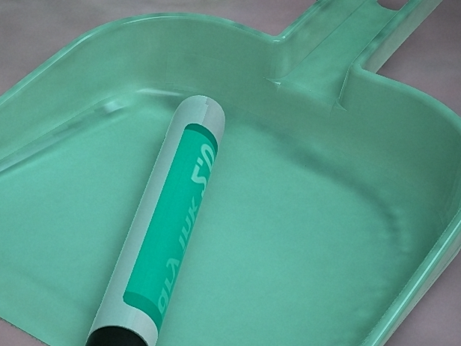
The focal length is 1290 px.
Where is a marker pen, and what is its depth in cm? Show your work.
Location: (189, 126)
Edges: (134, 214), (191, 233)
Span in the image = sqrt((191 - 134)^2 + (233 - 214)^2) = 60 px
Physical span: about 1.6 cm
Depth = focal length * physical span / span in the image = 1290 * 1.6 / 60 = 34.4 cm
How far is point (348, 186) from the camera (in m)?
0.390
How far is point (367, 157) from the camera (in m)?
0.394
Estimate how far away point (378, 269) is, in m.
0.359
